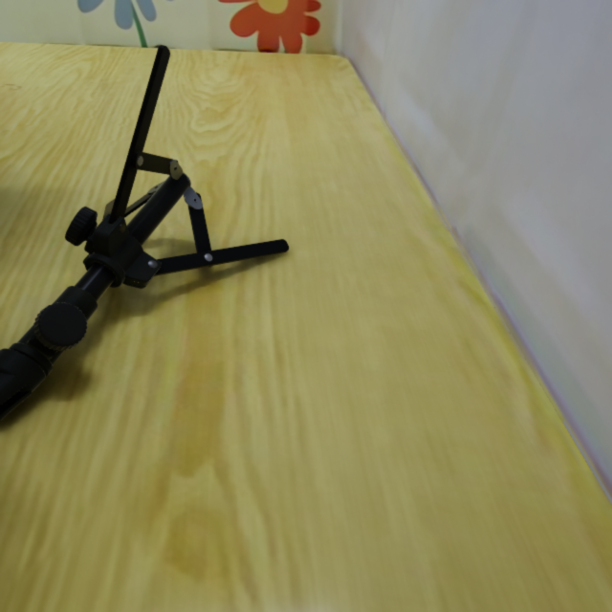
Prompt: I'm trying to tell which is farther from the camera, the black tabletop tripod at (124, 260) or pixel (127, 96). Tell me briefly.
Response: Pixel (127, 96) is the more distant one.

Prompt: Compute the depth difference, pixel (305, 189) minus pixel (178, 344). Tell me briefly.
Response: Pixel (305, 189) is farther by 15.5 centimeters.

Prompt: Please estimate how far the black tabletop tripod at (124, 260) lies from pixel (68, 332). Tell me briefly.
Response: It comes to 6.2 centimeters.

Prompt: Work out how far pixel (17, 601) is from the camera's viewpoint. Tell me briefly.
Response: That's 18.9 centimeters.

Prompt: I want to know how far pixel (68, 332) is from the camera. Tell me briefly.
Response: That's 25.0 centimeters.

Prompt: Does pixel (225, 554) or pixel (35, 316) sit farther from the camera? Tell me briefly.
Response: Pixel (35, 316) is the farther one.

